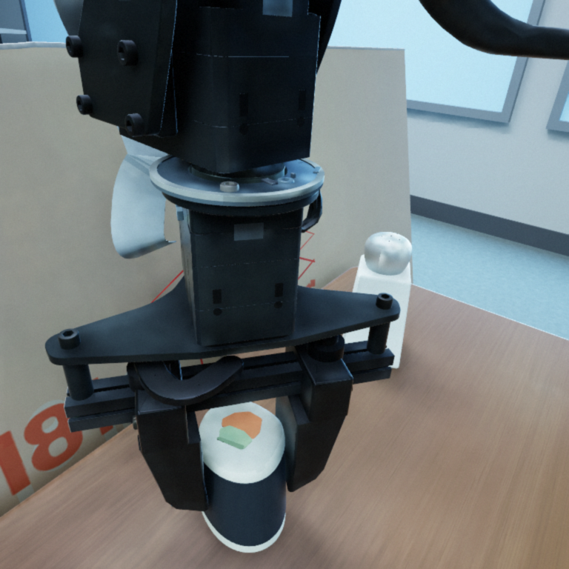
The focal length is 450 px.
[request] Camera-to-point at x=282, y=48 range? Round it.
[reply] 9 cm
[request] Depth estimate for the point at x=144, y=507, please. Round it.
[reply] 18 cm
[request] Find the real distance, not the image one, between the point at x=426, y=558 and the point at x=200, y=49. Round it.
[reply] 18 cm
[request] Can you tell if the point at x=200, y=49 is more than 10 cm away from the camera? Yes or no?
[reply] No
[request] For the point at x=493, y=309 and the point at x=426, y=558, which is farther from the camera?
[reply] The point at x=493, y=309
